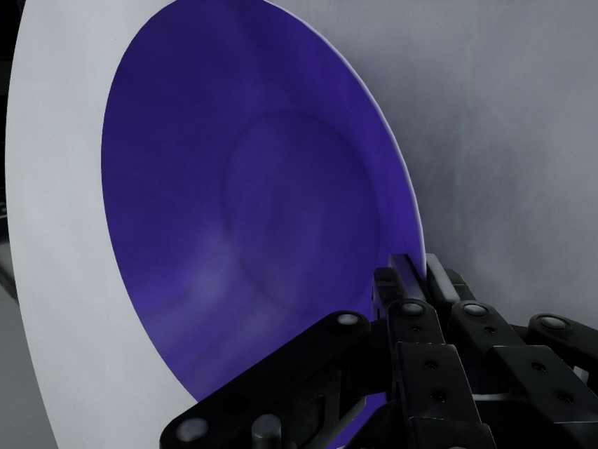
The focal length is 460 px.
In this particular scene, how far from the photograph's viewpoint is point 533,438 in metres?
0.082

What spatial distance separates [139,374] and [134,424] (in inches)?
2.76

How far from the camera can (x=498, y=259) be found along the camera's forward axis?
0.610ft

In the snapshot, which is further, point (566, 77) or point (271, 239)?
point (271, 239)

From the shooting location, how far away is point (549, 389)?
0.280 ft

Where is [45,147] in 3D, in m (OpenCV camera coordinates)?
(-0.243, -0.074, 0.448)

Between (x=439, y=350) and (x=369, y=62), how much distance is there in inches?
5.75

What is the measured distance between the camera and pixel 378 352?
11.4 cm

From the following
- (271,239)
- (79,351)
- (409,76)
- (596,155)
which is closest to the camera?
(596,155)

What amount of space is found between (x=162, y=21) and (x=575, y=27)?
0.160 m

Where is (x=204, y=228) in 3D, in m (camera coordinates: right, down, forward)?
(-0.057, 0.002, 0.278)

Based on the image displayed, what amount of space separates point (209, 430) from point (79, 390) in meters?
0.539

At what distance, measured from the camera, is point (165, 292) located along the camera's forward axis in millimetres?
276

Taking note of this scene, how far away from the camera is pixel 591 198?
0.524 ft

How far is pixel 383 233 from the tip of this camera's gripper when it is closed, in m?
0.035

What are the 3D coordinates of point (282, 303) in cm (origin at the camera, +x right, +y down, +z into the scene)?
(-1.0, 4.5, 26.2)

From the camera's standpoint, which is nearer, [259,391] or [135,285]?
[259,391]

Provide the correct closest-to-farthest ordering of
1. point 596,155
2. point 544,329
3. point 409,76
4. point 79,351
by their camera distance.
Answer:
point 544,329
point 596,155
point 409,76
point 79,351

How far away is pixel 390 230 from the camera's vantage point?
184 millimetres

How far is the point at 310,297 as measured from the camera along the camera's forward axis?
0.246m

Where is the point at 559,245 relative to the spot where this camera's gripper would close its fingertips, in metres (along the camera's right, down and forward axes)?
(0.057, -0.013, 0.003)

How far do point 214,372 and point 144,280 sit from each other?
0.069m

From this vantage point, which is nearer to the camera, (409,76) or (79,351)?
(409,76)

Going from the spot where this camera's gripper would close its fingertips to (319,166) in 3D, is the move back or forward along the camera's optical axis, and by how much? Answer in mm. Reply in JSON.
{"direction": "forward", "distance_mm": 54}

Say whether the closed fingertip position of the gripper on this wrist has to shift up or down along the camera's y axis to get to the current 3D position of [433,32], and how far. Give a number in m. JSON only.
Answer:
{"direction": "up", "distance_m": 0.097}

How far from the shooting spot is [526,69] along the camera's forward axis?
0.164 metres

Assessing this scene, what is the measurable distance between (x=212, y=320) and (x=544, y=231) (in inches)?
7.11
